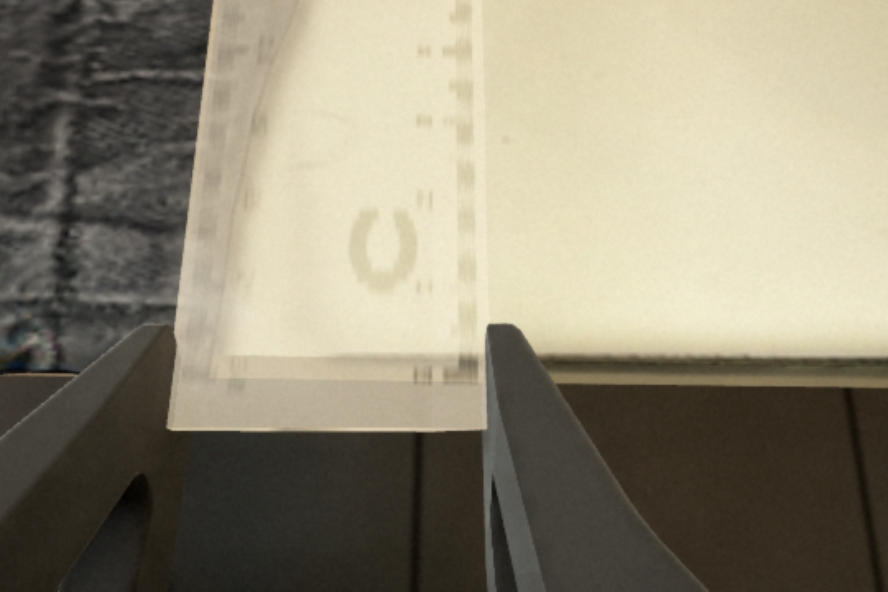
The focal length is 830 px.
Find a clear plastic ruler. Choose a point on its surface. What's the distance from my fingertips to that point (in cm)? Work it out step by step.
Where the fingertips would meet: at (333, 364), depth ≈ 9.0 cm
Clear plastic ruler: at (369, 74), depth ≈ 10.0 cm
Forward = object depth − fingertip depth = 10.0 − 9.0 = 1.0 cm
Right of the fingertips ≈ 0.3 cm
Down from the fingertips ≈ -3.3 cm
Straight-line distance = √(forward² + right² + down²) = √(1.0² + 0.3² + (-3.3)²) = 3.5 cm
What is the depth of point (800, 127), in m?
0.155
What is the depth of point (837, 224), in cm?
14.8
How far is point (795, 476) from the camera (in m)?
0.864
